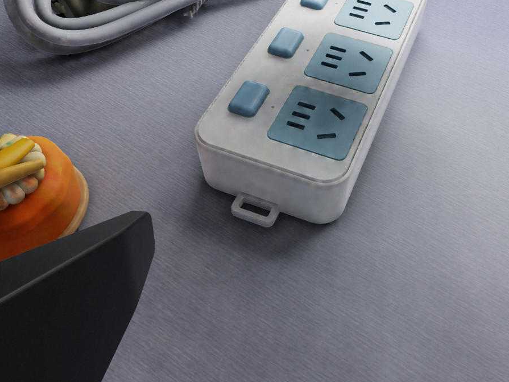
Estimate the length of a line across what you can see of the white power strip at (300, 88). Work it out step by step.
Actual span ≈ 7.1 cm
Opposite edges: (240, 63), (380, 122)
Apparent span = √((380 − 240)² + (122 − 63)²) = 152 px
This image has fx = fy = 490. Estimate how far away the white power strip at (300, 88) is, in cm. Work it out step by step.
Depth = focal length × actual span ÷ apparent span = 490 × 7.1 ÷ 152 = 22.9 cm
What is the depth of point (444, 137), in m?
0.25
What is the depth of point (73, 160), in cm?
23.1
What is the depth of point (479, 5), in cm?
31.6
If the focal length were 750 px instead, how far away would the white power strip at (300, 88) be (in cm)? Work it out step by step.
Depth = focal length × actual span ÷ apparent span = 750 × 7.1 ÷ 152 = 35.0 cm
